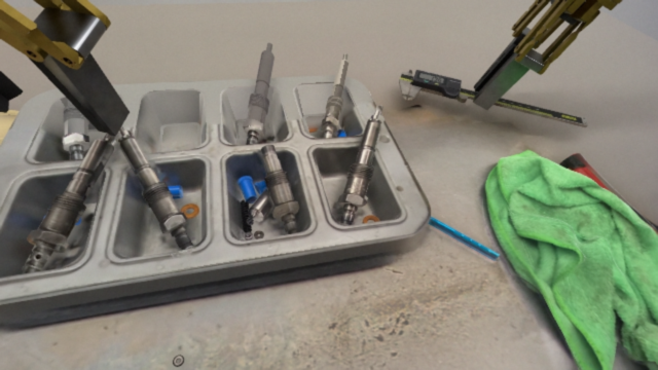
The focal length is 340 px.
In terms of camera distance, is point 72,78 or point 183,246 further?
point 183,246

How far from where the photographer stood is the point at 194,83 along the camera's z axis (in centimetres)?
37.8

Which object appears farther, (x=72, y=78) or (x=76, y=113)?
(x=76, y=113)

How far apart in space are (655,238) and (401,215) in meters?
0.237

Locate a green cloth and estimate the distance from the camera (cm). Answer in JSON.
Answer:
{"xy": [574, 268], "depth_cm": 28.0}

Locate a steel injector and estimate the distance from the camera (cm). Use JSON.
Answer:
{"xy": [44, 238], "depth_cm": 24.9}

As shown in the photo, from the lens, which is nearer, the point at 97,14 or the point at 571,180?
the point at 97,14

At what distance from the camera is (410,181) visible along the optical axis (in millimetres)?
309

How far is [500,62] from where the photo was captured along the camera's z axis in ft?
1.345

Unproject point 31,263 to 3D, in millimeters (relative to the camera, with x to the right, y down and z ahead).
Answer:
(-214, 56, 247)

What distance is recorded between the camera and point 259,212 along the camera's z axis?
29.1 centimetres

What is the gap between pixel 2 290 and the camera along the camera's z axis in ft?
0.696

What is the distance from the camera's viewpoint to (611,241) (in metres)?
0.303

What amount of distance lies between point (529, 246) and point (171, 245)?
1.021ft

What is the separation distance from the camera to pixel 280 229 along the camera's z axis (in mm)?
303

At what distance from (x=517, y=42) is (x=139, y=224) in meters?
0.437

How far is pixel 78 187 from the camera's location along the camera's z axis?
0.267 metres

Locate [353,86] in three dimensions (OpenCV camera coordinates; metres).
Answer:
(0.028, -0.116, 0.405)

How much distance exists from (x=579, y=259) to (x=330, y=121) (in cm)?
25.3
